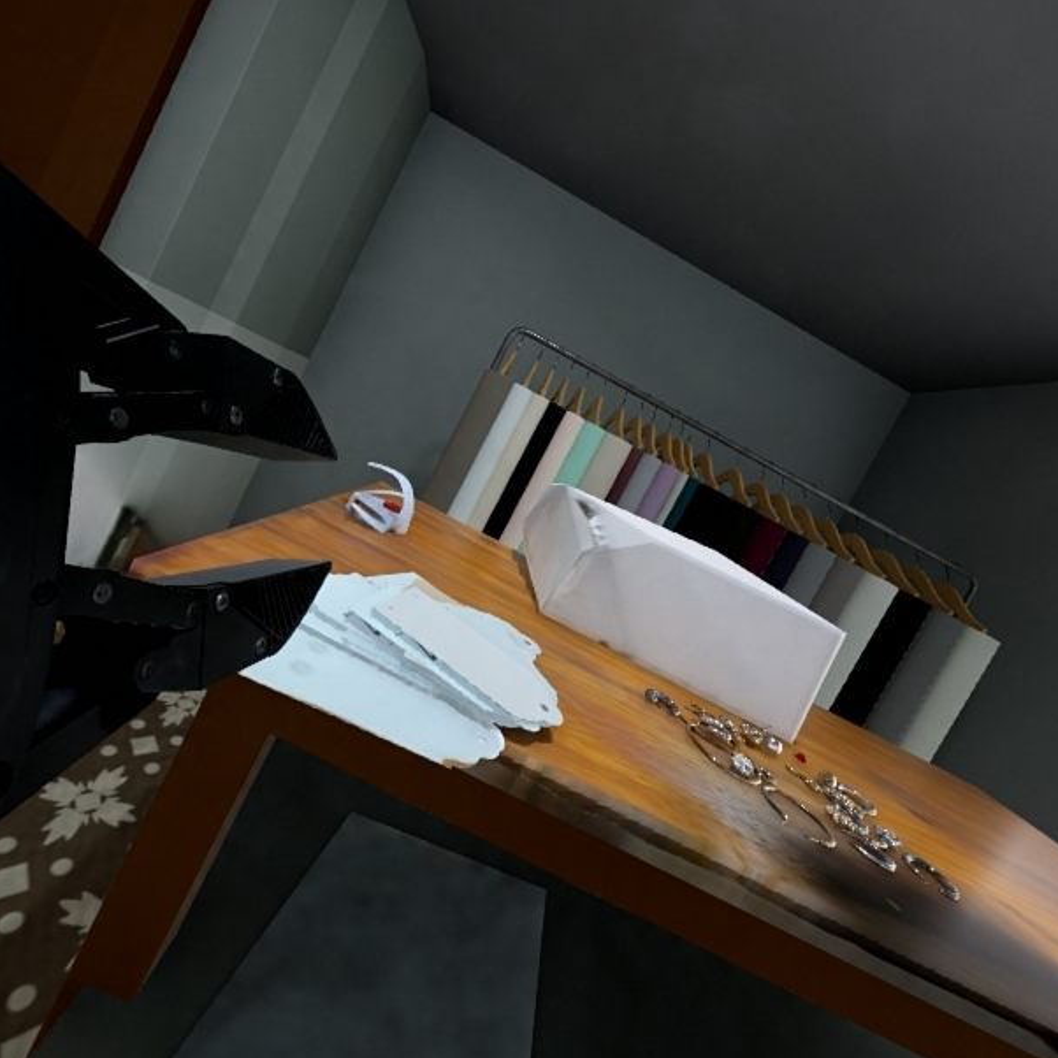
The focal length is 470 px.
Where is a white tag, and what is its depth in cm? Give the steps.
Position in the image: (410, 617)
Edges: (394, 595), (560, 723)
Apparent size = sqrt((560 - 394)**2 + (723 - 595)**2) = 210 px
Actual size ~ 12.2 cm
Distance from the camera = focal length * actual size / apparent size = 470 * 12.2 / 210 = 27.3 cm
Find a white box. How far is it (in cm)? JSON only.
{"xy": [682, 586], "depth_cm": 48.8}
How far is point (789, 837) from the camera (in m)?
0.297
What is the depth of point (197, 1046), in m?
0.323
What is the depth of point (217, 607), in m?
0.118
